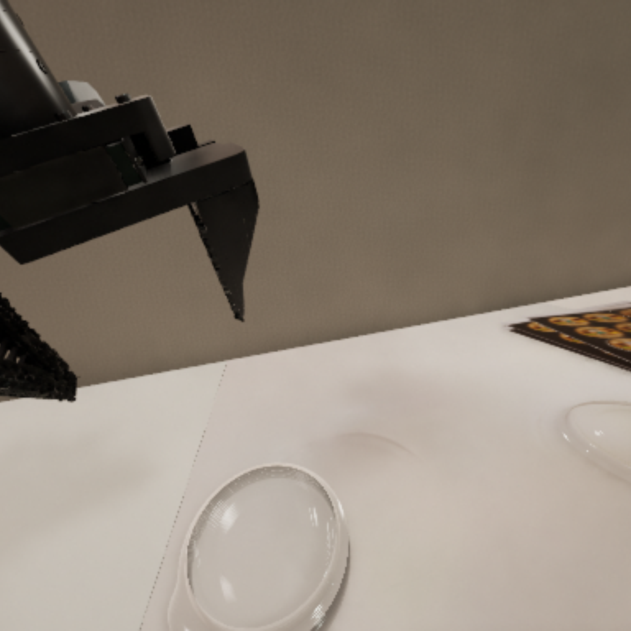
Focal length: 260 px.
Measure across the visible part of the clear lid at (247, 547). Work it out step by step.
True size ≈ 14.6 cm
Edge pixels: (182, 547), (348, 547)
Apparent size = 348 − 182 = 166 px
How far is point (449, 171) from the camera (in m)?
0.597
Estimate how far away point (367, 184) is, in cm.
59.2
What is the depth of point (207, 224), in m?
0.084
